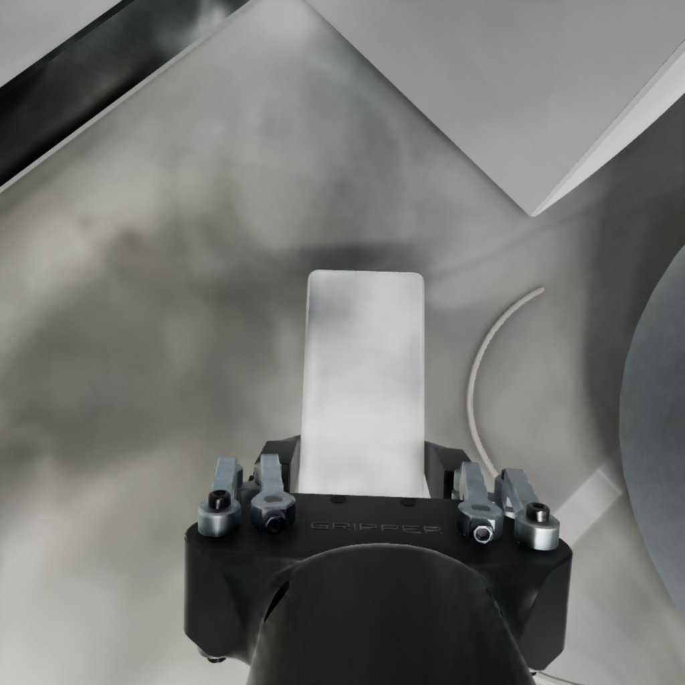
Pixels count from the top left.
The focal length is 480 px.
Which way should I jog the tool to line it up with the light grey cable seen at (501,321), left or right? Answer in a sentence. Measured against the claw, the light grey cable seen at (501,321) lies right.
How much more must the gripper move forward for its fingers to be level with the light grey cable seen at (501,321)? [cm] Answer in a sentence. For the fingertips to be even with the light grey cable seen at (501,321), the arm must advance 17.4cm.
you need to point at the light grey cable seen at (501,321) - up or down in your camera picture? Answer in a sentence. Seen from the hand camera, aiming at the light grey cable seen at (501,321) calls for a shift up.
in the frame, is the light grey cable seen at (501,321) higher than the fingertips Yes.
